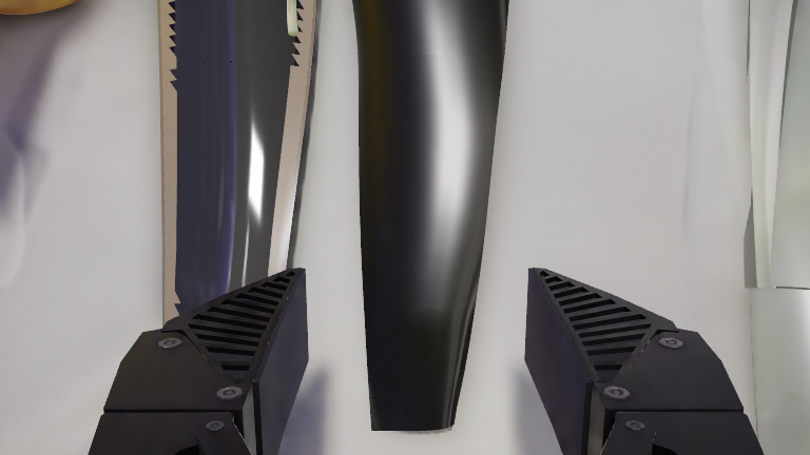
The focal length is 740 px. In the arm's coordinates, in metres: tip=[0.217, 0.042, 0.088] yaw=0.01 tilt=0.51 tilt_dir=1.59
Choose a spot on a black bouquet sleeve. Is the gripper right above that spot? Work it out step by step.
Black bouquet sleeve: pixel (435, 264)
Spot straight below the gripper: (414, 328)
Error right in the picture ≈ 0.007 m
Error up in the picture ≈ 0.022 m
Picture right, in the arm's axes = (cos(yaw), sin(yaw)) = (cos(0.01), sin(0.01)) = (1.000, 0.010)
Picture up, in the arm's axes = (-sin(yaw), cos(yaw)) = (-0.010, 1.000)
Move = error right · picture right + error up · picture up = 0.007 · (1.000, 0.010) + 0.022 · (-0.010, 1.000) = (0.007, 0.022) m
New position = tip + move = (0.217, 0.042) + (0.007, 0.022) = (0.224, 0.064) m
Distance to move = √(0.007² + 0.022²) = 0.023 m
Lined up (within 0.02 m)? 0.023 ≥ 0.02, so no
